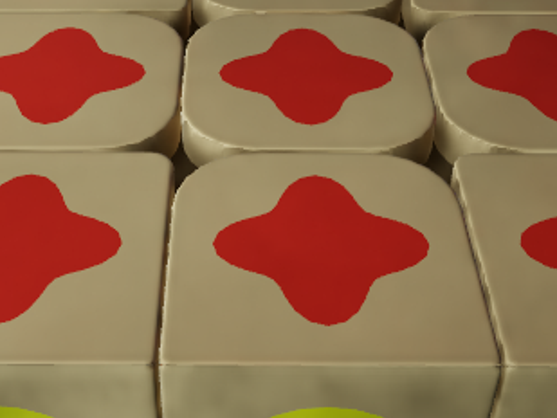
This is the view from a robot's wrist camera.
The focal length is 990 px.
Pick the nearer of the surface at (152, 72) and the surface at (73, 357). The surface at (73, 357)
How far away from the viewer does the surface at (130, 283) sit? 0.09 metres
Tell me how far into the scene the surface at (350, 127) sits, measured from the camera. 0.11 metres
